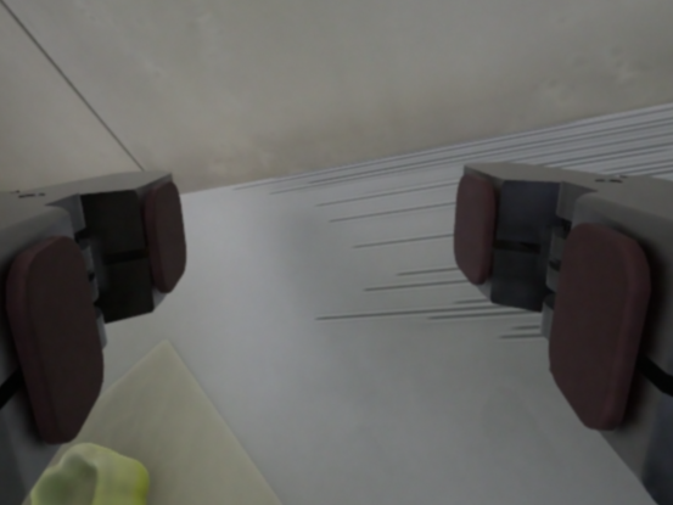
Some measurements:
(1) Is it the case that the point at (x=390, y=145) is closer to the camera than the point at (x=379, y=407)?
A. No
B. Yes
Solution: A.
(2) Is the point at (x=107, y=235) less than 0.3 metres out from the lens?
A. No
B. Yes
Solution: B.
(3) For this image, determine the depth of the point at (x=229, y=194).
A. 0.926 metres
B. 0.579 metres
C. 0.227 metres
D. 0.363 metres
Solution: D.
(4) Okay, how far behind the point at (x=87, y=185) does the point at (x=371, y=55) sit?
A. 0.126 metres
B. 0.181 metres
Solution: B.
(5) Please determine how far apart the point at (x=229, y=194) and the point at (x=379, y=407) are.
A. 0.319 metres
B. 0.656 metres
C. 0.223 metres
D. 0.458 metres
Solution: C.
